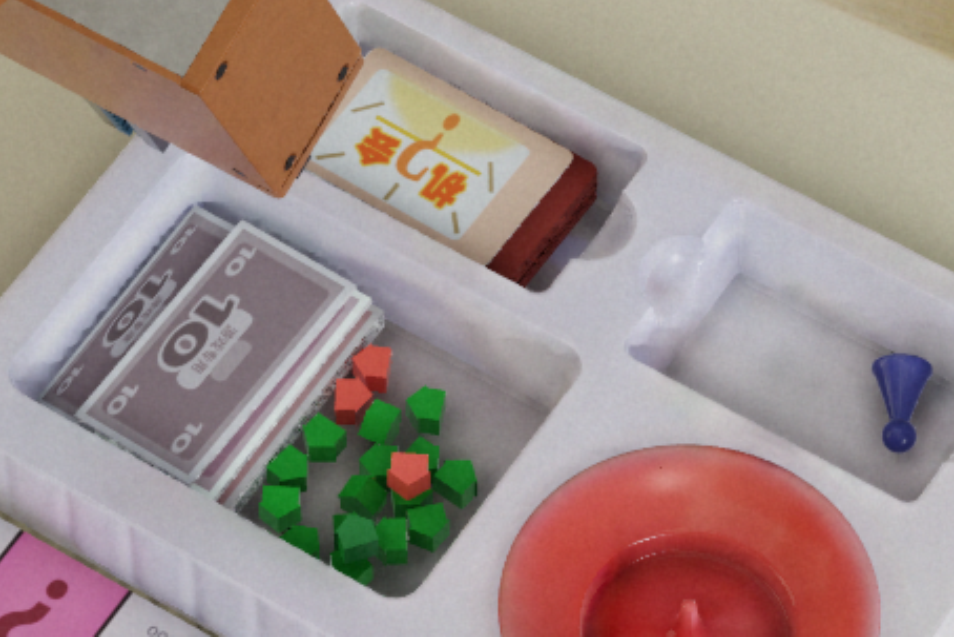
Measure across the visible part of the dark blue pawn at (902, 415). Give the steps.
True span ~ 2.8 cm
Edge pixels: (902, 353), (902, 454)
Apparent span = 454 - 353 = 101 px
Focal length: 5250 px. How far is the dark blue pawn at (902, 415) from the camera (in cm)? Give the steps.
Distance from the camera = focal length * true span / apparent span = 5250 * 2.8 / 101 = 145.5 cm
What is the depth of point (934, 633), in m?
1.40
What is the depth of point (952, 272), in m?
1.47
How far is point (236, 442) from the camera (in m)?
1.46
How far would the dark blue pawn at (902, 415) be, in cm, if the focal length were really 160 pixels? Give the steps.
Distance from the camera = focal length * true span / apparent span = 160 * 2.8 / 101 = 4.4 cm
